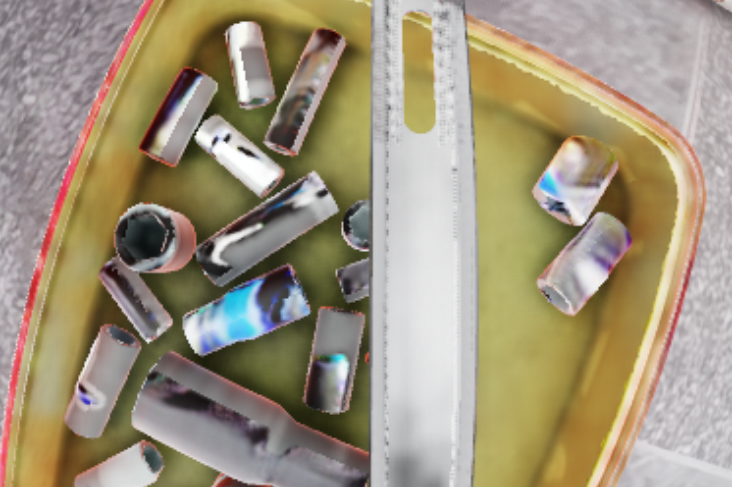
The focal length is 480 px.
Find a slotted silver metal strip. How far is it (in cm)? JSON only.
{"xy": [426, 193], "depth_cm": 9.8}
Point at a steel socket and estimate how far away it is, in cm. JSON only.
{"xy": [340, 354], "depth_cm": 17.8}
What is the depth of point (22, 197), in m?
0.184
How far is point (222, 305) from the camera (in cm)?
17.4
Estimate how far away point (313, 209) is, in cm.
17.6
